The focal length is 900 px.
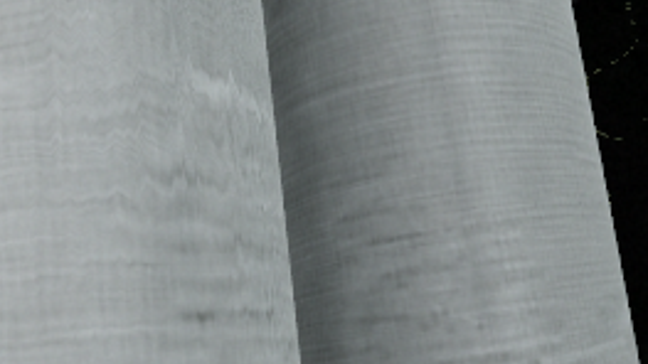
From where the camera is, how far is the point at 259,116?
13.9 cm

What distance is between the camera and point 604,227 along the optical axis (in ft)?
0.697

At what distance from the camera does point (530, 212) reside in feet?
0.622

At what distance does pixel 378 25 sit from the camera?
0.192 metres

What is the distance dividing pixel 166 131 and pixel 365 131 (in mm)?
76

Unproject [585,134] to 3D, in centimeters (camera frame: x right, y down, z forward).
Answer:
(5.9, -1.1, 21.4)

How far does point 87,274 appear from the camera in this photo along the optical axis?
0.110 m

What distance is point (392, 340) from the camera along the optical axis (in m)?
0.183

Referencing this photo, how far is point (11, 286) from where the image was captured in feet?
0.353

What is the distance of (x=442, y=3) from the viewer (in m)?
0.192

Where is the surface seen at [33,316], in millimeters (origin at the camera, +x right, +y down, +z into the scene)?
(-36, 16, 107)

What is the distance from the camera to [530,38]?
20.2cm

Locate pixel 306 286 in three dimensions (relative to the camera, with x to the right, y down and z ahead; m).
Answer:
(-0.004, 0.023, 0.200)
